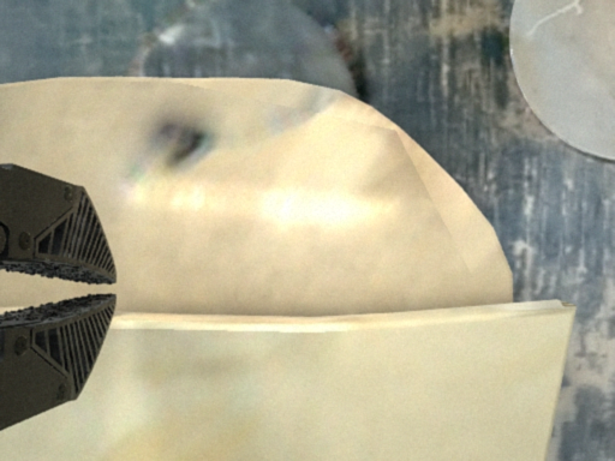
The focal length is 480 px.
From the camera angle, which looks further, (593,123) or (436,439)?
(593,123)

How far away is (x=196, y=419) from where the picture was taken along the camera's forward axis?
205 millimetres

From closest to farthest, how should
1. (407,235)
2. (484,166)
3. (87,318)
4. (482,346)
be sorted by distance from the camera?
(87,318) < (482,346) < (407,235) < (484,166)

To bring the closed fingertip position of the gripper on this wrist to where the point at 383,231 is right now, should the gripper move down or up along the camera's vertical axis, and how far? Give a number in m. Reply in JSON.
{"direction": "up", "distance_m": 0.023}

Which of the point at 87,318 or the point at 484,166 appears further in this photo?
the point at 484,166

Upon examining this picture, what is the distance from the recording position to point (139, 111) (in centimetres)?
22.9

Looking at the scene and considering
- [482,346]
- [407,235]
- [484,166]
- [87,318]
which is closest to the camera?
[87,318]

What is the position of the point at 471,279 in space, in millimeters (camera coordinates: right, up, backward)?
(76, -23, -223)

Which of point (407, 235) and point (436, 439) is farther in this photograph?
point (407, 235)

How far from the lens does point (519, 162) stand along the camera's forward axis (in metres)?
0.244

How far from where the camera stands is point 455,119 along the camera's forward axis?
0.805 ft

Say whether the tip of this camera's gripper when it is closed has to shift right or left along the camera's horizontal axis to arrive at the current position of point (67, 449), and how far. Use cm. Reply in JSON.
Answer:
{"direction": "left", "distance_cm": 2.0}

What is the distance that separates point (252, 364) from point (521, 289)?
141mm

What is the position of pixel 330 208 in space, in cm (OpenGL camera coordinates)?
(1.1, 1.0, -22.5)

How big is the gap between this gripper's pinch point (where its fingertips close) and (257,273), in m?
0.069

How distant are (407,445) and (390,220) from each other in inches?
3.86

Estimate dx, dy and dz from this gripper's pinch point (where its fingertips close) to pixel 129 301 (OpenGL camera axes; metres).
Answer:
(-0.002, -0.011, -0.037)

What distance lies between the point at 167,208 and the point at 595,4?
0.770 ft

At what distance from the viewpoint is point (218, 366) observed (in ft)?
0.670

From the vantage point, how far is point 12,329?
4.69 inches

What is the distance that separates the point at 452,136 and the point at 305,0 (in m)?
0.103

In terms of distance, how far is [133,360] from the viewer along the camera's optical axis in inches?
8.10

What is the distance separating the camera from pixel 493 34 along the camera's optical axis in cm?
24.5

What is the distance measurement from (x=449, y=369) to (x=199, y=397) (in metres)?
0.106

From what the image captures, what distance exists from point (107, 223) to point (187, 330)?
69mm

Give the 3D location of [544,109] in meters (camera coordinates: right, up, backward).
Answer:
(0.119, 0.061, -0.241)

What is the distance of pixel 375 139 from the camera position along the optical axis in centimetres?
22.5
